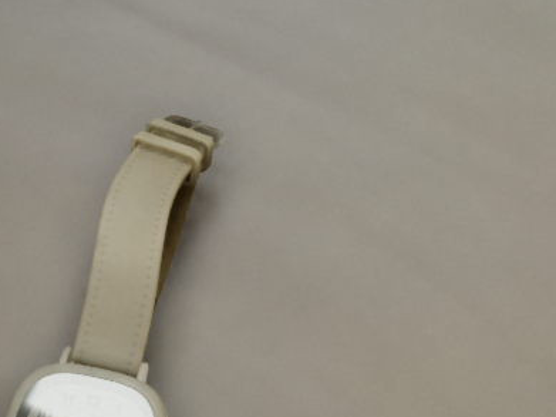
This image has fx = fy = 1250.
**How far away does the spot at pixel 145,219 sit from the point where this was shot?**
0.269 m

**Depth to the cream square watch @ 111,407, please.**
0.254 m

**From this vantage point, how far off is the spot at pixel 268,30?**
0.349 m

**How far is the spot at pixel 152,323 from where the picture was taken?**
0.291 m

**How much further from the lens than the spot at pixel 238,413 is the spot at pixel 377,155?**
0.047 m

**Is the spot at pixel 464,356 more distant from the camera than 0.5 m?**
No

